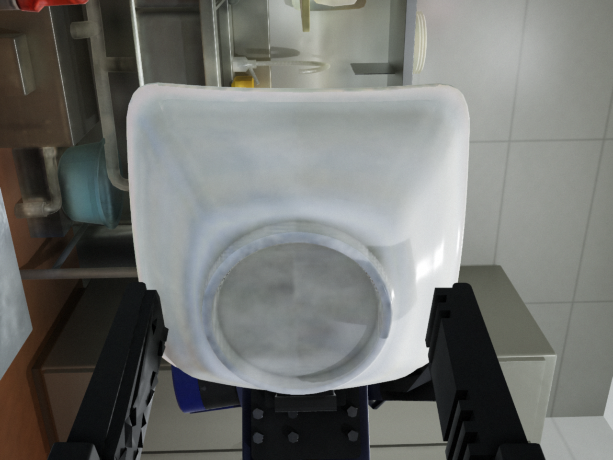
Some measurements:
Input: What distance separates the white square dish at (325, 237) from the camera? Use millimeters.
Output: ~126 mm
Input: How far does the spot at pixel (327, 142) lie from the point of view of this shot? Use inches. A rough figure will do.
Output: ~5 in
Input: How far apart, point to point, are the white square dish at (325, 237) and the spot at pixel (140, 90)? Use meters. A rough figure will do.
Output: ~0.06 m
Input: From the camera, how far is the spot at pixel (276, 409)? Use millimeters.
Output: ~161 mm
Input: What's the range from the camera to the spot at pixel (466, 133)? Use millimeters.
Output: ~153 mm
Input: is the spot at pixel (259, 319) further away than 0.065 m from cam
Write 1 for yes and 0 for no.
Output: 1
